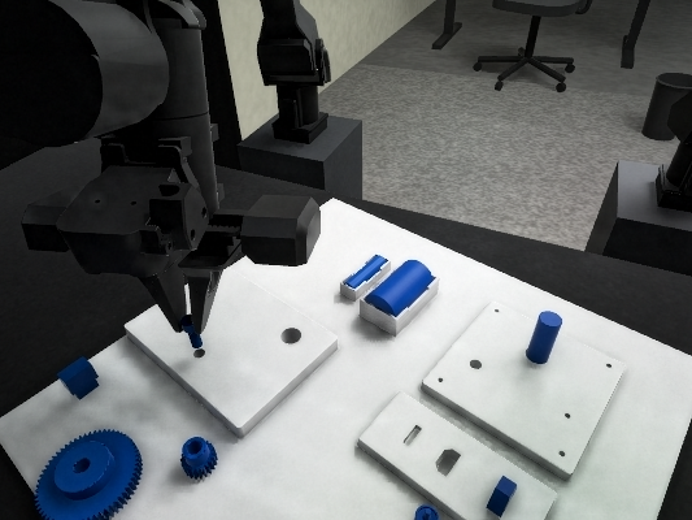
depth to the slim blue cylinder at x=370, y=267 (millimeters)	448
the large blue cylinder at x=392, y=293 range from camera (millimeters)	397
far object the point at x=49, y=373 vs the point at x=587, y=221	point at x=587, y=221
the blue block at x=81, y=384 depth from viewpoint (millimeters)	355
lens-to-point at x=394, y=245 distance (millimeters)	497
camera-to-point at x=636, y=462 distance (millimeters)	317
